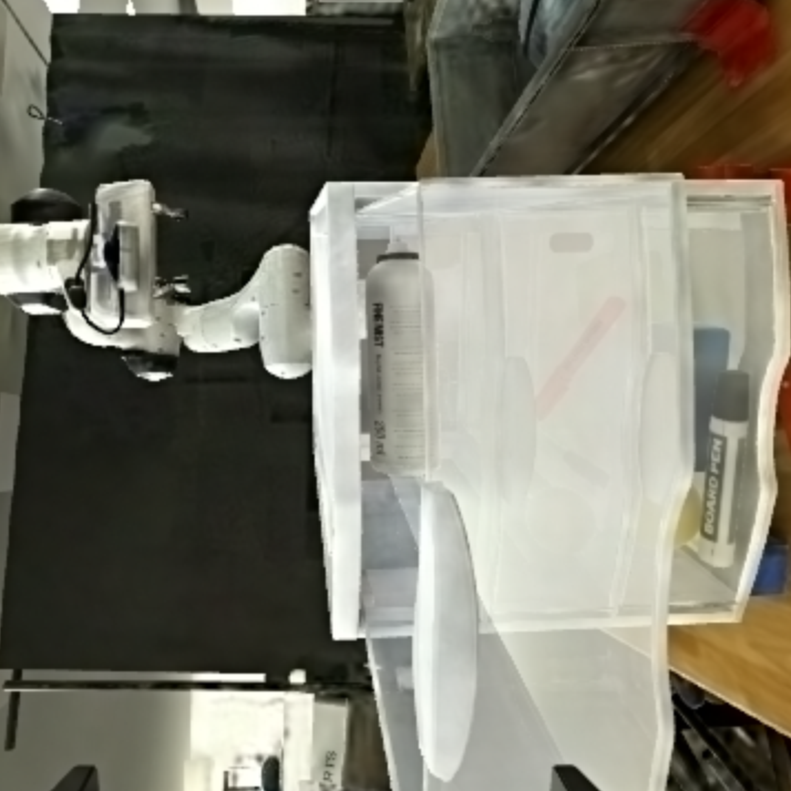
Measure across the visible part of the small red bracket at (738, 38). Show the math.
Physical size ≈ 5.9 cm
Edge pixels: (706, 0), (761, 65)
Apparent size = √((761 - 706)² + (65 - 0)²) = 85 px
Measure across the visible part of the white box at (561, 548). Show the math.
Physical size ≈ 25.7 cm
Edge pixels: (323, 553), (764, 545)
Apparent size = √((764 - 323)² + (553 - 545)²) = 441 px
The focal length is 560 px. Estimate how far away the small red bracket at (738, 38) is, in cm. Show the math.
Distance from the camera = focal length · physical size / apparent size = 560 · 5.9 / 85 = 38.9 cm
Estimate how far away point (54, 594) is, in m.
1.224
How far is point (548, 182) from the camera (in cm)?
15.1
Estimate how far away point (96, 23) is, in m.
1.675
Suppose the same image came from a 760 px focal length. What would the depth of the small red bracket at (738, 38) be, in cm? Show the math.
Distance from the camera = focal length · physical size / apparent size = 760 · 5.9 / 85 = 52.8 cm
